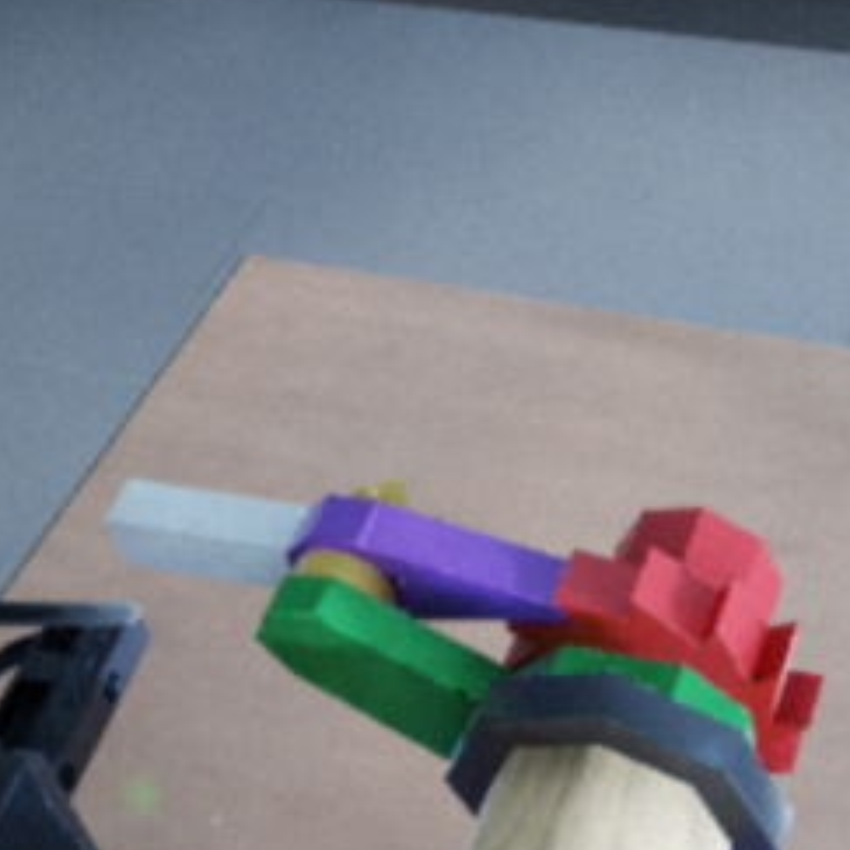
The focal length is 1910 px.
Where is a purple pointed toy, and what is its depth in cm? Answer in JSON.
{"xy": [452, 582], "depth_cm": 21.5}
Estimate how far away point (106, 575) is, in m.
0.491
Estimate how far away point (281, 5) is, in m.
2.069
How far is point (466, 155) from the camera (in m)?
1.855
